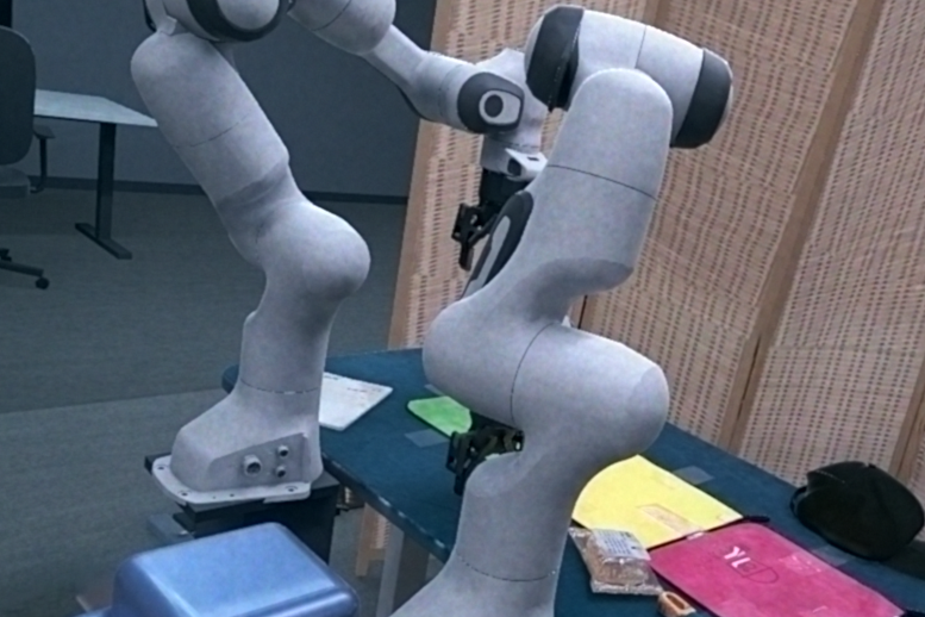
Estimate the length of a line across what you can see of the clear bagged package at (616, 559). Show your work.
Real span ~ 8.4 cm
Endpoints: (589, 571), (645, 548)
Span in the image = sqrt((645 - 589)**2 + (571 - 548)**2) = 61 px
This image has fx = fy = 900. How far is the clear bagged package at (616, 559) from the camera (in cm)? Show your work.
Depth = focal length * real span / span in the image = 900 * 8.4 / 61 = 123.9 cm
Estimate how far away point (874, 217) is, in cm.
175.3
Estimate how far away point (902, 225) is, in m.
1.671
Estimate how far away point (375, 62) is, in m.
1.261
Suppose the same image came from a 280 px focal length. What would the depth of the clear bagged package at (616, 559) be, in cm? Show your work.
Depth = focal length * real span / span in the image = 280 * 8.4 / 61 = 38.6 cm
